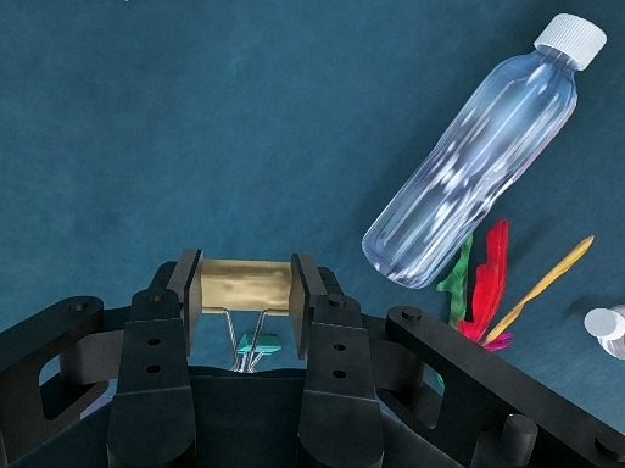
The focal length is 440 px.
The clear bottle at (502,124) is approximately 5.1cm in width.
Looking at the pale yellow binder clip at (228,278) and the clear bottle at (502,124), what sits nearer the lens is the pale yellow binder clip.
The camera's distance to the colourful feather shuttlecock at (485,296) comes out to 38.7cm.
A string stretched from the colourful feather shuttlecock at (485,296) to the pale yellow binder clip at (228,278) would measure 31.4cm.
